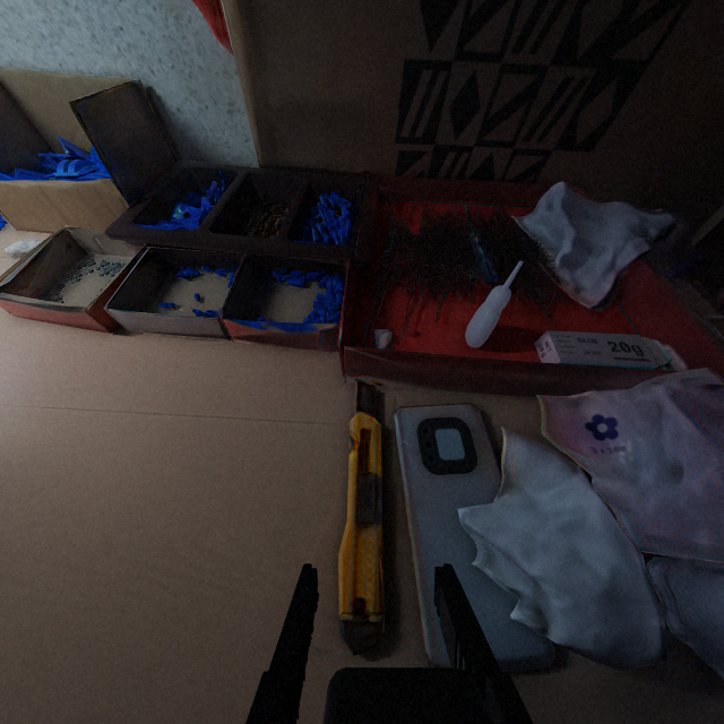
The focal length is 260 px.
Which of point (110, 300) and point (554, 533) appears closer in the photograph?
point (554, 533)

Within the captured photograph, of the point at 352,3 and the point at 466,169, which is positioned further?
the point at 466,169

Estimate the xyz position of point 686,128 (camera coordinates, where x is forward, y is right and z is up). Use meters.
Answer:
(0.352, 0.436, 0.314)

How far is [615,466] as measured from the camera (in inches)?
7.90

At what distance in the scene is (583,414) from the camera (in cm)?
22.3

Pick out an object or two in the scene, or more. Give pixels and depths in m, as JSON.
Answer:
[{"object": "white cloth", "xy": [601, 244], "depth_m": 0.338}, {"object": "yellow utility knife", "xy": [365, 627], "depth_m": 0.158}, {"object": "crumpled white sheet", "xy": [534, 513], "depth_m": 0.179}]

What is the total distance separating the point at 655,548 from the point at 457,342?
0.196 meters

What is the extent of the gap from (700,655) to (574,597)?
0.098m

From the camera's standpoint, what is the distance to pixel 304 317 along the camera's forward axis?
295 mm

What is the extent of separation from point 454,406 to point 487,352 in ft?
0.268

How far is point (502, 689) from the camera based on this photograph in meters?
0.067

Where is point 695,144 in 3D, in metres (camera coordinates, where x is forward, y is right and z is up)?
(0.366, 0.466, 0.304)

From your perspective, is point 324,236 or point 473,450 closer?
point 473,450

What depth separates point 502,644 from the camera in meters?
0.157

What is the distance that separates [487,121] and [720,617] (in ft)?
1.689

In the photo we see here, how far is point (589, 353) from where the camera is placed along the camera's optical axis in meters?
0.252

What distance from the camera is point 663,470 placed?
18.0cm

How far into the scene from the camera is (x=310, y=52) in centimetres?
29.4
